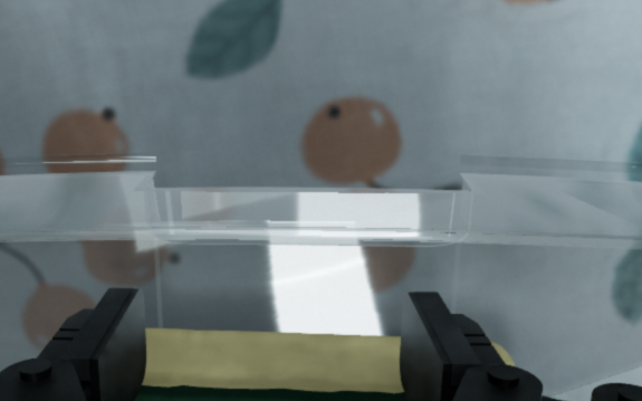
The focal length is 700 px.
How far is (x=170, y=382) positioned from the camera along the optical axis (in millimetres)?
154

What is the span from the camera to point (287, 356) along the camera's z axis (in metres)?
0.166

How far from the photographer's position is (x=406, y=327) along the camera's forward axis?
0.151 meters

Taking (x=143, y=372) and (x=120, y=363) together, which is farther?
(x=143, y=372)

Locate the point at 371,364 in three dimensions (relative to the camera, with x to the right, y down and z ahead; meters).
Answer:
(0.012, 0.039, 0.164)

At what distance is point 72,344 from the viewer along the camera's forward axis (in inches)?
4.76

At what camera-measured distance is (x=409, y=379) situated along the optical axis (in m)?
0.148

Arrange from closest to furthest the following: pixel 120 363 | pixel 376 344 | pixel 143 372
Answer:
pixel 120 363, pixel 143 372, pixel 376 344

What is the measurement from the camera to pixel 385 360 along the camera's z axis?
166 millimetres

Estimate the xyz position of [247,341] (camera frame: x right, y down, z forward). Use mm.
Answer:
(-18, 35, 173)

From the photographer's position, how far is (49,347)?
128 millimetres

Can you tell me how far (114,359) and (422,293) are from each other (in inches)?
2.58

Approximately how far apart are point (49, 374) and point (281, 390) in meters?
0.059

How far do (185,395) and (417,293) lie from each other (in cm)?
5.5

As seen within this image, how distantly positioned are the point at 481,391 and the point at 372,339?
0.070 meters

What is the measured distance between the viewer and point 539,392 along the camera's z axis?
0.357 ft

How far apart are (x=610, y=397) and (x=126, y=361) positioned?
0.288ft

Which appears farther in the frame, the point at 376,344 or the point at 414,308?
the point at 376,344

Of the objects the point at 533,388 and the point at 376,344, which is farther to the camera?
the point at 376,344

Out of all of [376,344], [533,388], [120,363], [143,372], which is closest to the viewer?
[533,388]

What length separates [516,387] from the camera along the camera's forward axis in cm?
11.0

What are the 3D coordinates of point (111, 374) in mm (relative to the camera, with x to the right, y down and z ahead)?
(-38, 32, 125)
